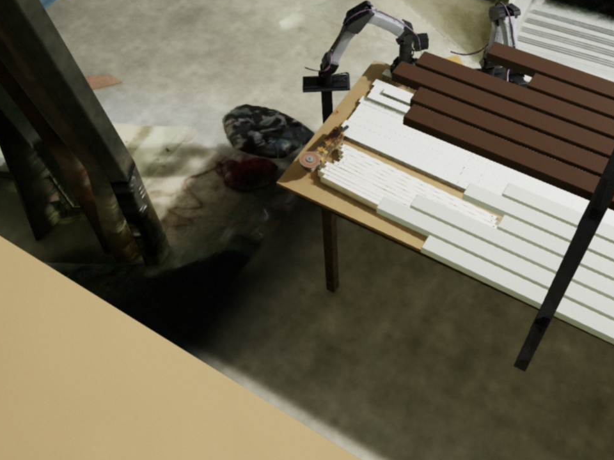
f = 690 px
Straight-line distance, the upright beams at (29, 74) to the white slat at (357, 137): 1.37 metres.
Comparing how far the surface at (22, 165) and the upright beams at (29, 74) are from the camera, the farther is the surface at (22, 165).
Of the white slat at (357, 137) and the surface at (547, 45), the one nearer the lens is the white slat at (357, 137).
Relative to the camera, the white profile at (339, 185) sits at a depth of 2.90 metres.
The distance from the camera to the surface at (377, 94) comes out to 3.20 metres.
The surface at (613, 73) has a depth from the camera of 4.36 metres.
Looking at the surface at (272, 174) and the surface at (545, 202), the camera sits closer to the surface at (545, 202).
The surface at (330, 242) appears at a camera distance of 3.24 metres.
